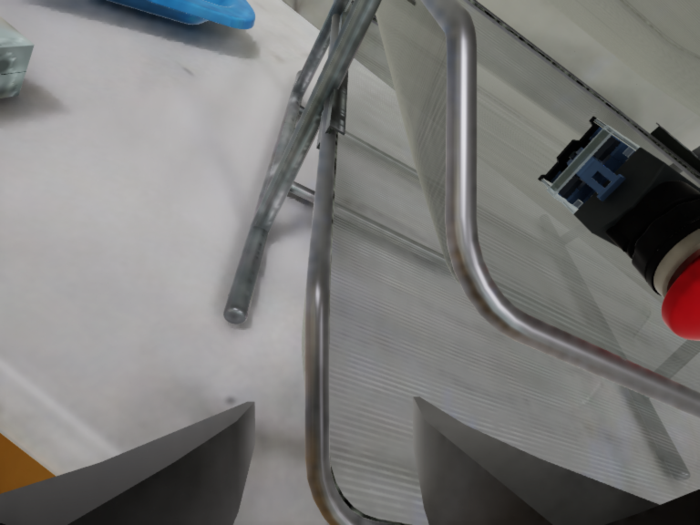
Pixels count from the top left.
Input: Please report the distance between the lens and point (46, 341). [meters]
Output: ~0.13 meters
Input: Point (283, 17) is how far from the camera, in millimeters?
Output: ~443 millimeters
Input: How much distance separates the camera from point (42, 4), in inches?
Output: ~9 inches
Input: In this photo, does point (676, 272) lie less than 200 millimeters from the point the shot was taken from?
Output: Yes
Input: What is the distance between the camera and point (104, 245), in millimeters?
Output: ~158 millimeters
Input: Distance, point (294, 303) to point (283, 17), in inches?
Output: ~15 inches
